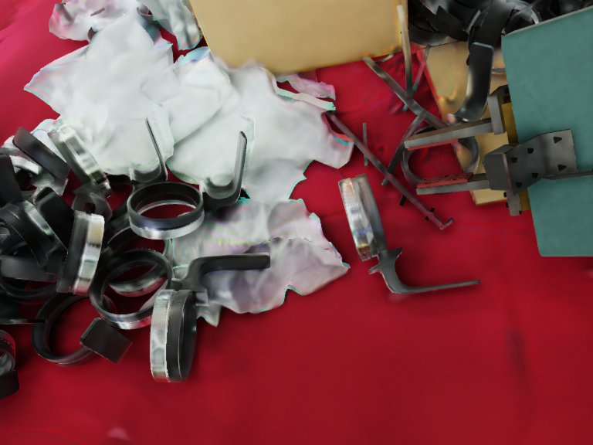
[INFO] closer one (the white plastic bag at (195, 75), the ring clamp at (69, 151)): The ring clamp
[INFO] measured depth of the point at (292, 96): 0.518 metres
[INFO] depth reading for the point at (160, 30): 0.693 metres
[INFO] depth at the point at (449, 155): 0.469 metres
